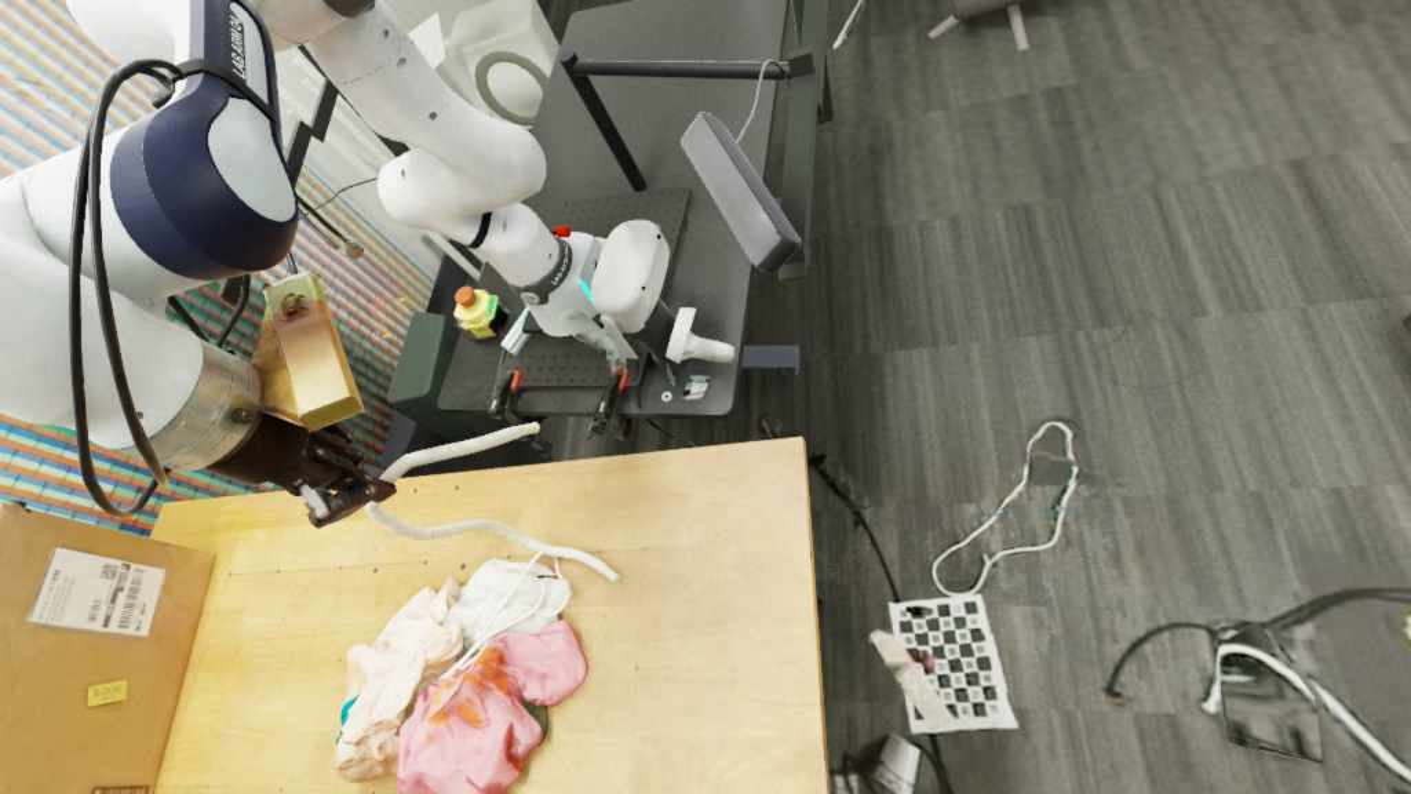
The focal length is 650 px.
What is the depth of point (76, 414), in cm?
33.3
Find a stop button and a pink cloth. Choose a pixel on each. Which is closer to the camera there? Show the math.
Stop button: pixel (474, 317), depth ≈ 125.9 cm
Pink cloth: pixel (441, 753), depth ≈ 75.5 cm
Compare the depths: 75.5 < 125.9
Answer: pink cloth
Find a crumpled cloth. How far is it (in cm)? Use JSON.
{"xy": [378, 669], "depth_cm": 83.1}
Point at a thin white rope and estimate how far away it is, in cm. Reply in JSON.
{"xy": [448, 673], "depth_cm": 81.5}
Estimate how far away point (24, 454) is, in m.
1.224
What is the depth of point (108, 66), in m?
1.412
